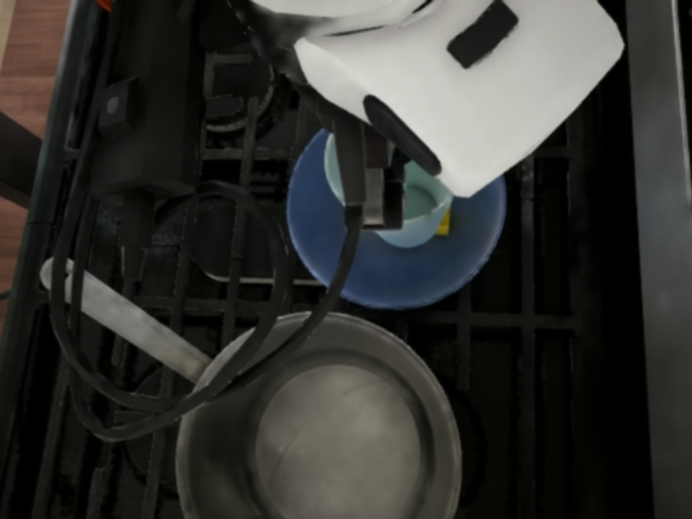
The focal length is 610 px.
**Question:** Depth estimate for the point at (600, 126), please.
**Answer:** 0.556 m.

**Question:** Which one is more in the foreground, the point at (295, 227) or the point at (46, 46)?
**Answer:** The point at (295, 227).

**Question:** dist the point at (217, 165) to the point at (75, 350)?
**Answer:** 0.453 m.

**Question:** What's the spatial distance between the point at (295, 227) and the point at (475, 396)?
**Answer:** 0.223 m.

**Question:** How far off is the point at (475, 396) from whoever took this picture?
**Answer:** 0.545 m.

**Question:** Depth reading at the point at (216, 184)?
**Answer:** 0.226 m.

